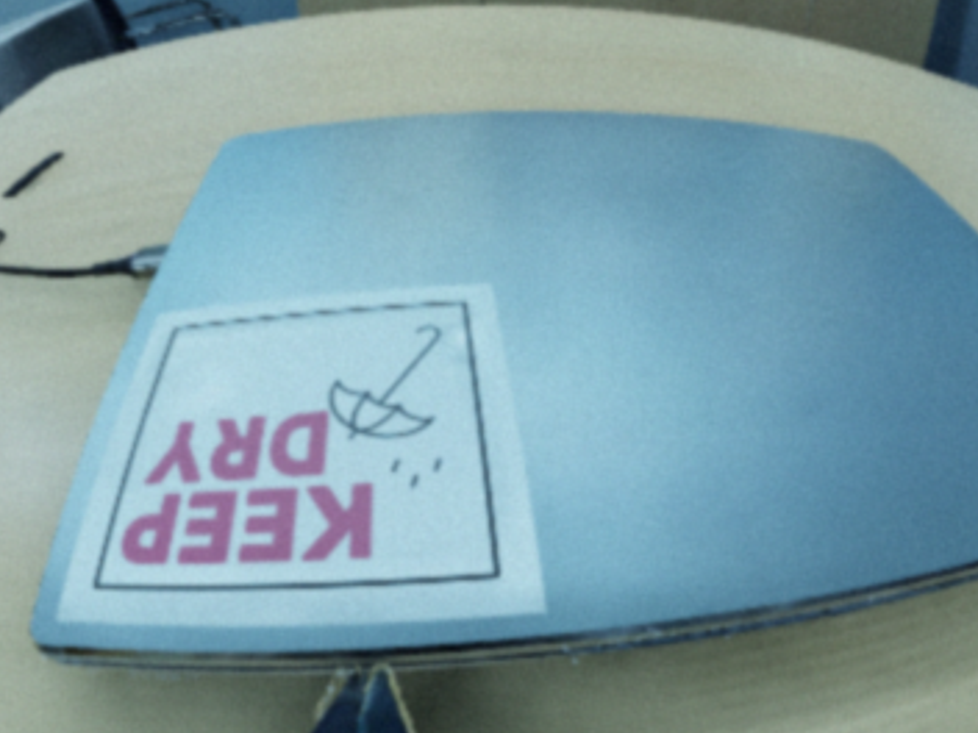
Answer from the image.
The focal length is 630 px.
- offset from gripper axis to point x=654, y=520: right by 53 mm, up by 24 mm
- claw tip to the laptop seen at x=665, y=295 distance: 121 mm
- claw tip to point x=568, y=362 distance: 83 mm
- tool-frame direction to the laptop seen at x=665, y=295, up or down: up
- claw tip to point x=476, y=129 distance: 213 mm
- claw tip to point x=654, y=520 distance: 61 mm
